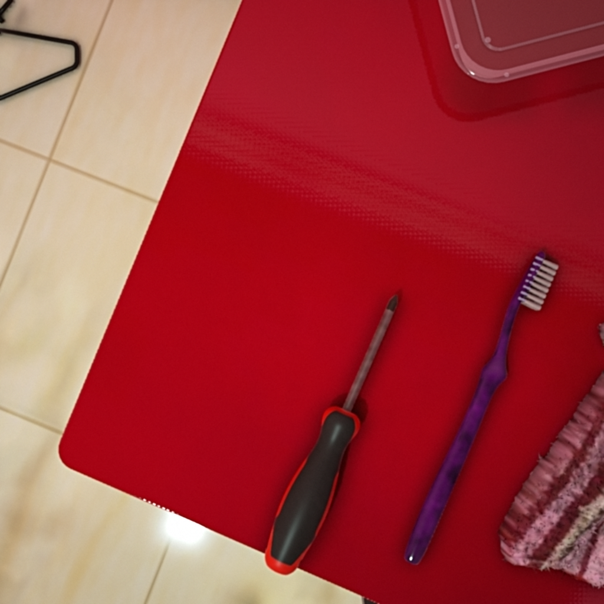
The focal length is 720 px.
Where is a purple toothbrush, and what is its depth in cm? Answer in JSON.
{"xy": [417, 548], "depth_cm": 38.4}
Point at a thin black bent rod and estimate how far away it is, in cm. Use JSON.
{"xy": [55, 75], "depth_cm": 114.5}
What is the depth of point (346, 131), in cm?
40.2
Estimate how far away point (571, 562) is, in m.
0.377
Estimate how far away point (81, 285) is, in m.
1.139
